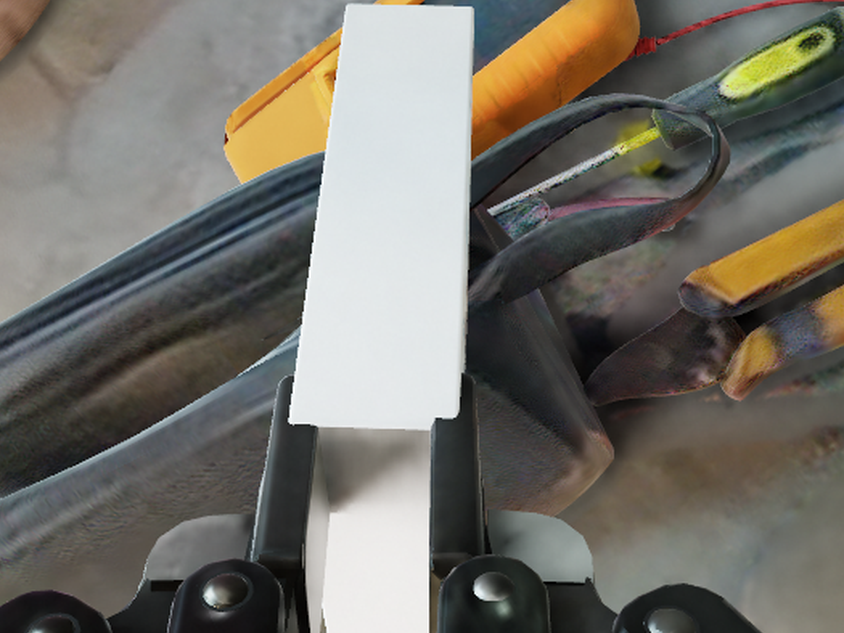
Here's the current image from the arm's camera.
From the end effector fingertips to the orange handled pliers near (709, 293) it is 315 mm.
